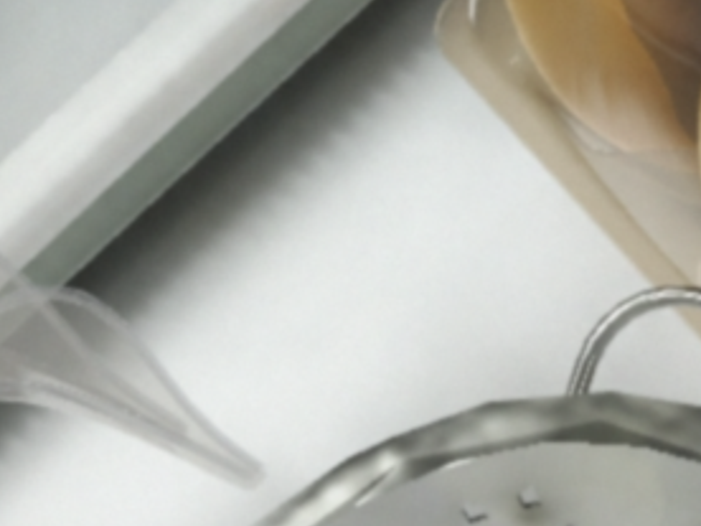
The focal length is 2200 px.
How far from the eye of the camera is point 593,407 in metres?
0.242

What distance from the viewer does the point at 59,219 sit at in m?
0.324

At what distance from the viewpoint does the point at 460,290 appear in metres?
0.315

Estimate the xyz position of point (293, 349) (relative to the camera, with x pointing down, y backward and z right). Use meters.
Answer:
(0.013, -0.323, -0.008)

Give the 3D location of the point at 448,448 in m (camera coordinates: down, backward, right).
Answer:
(0.021, -0.248, 0.011)

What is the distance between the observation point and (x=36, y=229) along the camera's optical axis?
322 millimetres

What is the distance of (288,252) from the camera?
335mm

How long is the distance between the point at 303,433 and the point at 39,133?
0.060 metres

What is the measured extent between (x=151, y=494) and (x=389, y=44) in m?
0.084

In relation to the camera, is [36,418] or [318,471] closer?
[318,471]

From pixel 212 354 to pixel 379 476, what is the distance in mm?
84

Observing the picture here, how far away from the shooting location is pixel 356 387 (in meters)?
0.313

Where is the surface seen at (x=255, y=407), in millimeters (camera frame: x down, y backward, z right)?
(21, -320, -14)

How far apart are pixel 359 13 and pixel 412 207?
0.045 m

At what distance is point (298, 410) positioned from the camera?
1.035 feet

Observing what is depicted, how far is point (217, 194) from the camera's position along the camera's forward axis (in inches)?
13.77

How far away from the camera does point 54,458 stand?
0.332 meters
